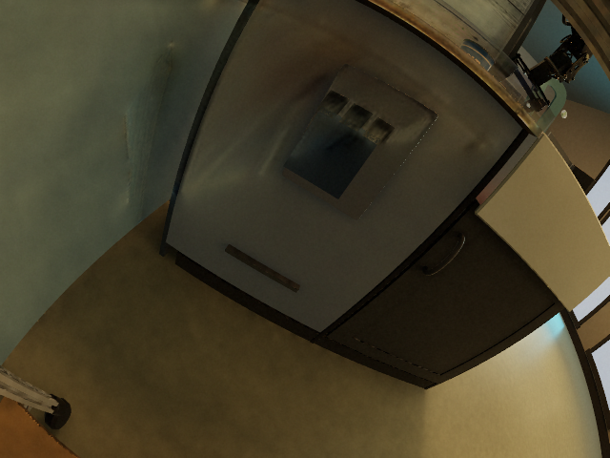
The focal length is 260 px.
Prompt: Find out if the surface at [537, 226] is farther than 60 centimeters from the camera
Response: nope

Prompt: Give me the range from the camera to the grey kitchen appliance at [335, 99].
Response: ~24.9 centimeters

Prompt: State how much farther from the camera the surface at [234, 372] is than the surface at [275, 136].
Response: ~10.5 centimeters

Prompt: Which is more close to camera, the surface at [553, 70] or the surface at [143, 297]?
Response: the surface at [553, 70]

